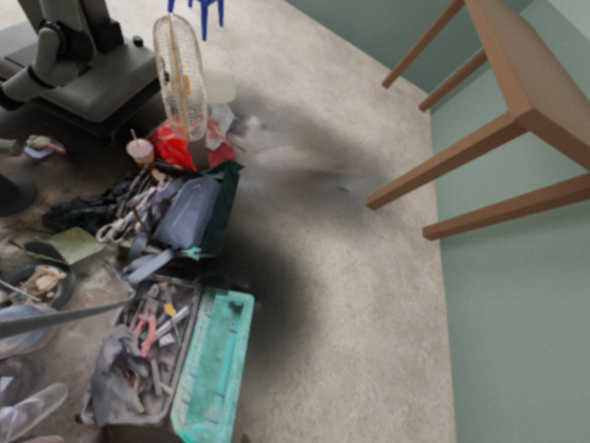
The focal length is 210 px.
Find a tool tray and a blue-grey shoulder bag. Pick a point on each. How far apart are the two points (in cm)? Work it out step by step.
Tool tray: at (218, 374), depth ≈ 71.4 cm
Blue-grey shoulder bag: at (178, 232), depth ≈ 68.3 cm
Difference in the image plane ≈ 49.2 cm
Depth difference = 71.4 - 68.3 = 3.1 cm
Straight-line distance = √(difference in the image plane² + depth difference²) = √(49.2² + 3.1²) = 49.3 cm
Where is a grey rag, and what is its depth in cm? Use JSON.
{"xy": [120, 397], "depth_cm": 56.5}
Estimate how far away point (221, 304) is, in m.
0.803
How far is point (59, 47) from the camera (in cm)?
53.0
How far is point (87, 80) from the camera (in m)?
0.831
